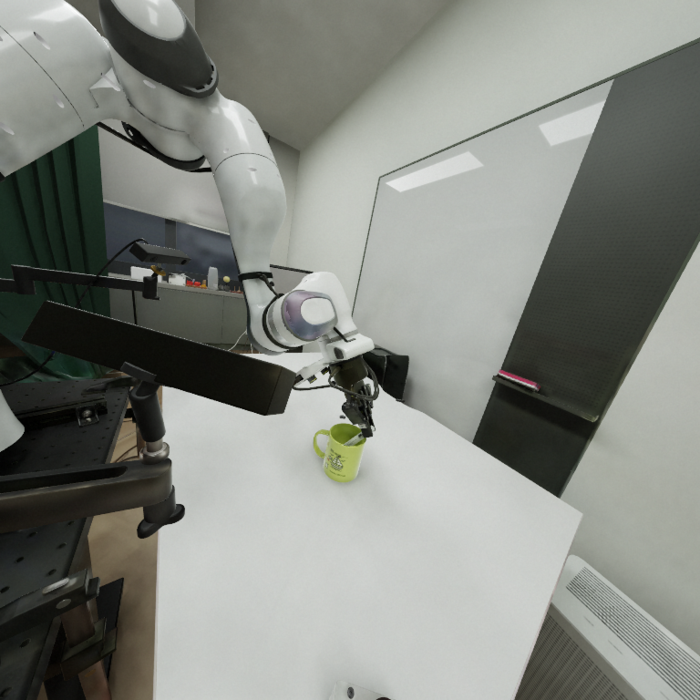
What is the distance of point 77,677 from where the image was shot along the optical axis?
1.507 feet

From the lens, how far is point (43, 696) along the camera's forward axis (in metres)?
0.59

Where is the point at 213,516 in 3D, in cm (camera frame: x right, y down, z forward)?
(-23.1, 28.2, 39.5)

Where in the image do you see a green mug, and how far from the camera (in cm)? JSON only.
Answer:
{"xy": [344, 457], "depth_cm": 49.3}

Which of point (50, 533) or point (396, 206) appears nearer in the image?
point (50, 533)

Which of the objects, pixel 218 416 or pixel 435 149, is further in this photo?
pixel 435 149

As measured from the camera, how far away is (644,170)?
2.171 feet

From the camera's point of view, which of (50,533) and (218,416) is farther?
(218,416)

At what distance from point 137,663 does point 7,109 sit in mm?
1251

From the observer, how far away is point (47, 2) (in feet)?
0.89

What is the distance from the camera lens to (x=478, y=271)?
41.22 inches

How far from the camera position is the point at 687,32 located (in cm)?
61.7

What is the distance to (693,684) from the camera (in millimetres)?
480

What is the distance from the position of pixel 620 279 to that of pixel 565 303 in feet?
0.44

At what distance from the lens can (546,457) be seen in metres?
0.83

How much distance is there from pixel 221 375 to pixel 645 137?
1.22 metres

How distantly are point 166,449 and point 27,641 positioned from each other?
0.756ft

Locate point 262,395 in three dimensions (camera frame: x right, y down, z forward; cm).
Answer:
(-5.1, 2.6, 13.5)
